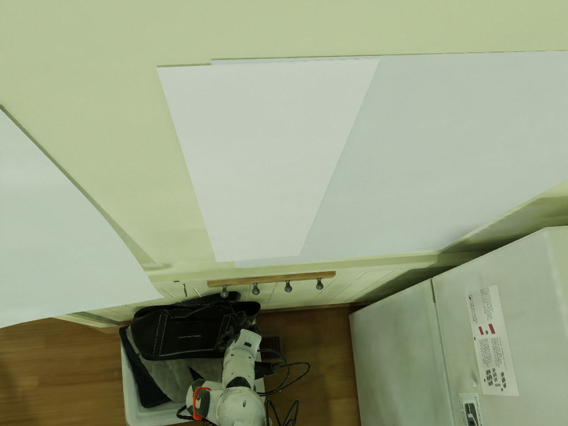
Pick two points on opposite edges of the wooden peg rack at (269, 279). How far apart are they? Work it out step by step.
Real size ≈ 31.9 cm
Edges: (206, 284), (336, 274)
Size in the image = sqrt((336 - 206)^2 + (284 - 274)^2) = 130 px
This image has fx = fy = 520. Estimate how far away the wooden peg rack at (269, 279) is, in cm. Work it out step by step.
Depth = focal length * real size / size in the image = 520 * 31.9 / 130 = 127.6 cm
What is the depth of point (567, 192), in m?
0.827
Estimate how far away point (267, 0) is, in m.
0.320
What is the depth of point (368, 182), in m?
0.676
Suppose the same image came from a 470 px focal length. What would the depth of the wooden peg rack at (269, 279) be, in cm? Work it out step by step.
Depth = focal length * real size / size in the image = 470 * 31.9 / 130 = 115.3 cm
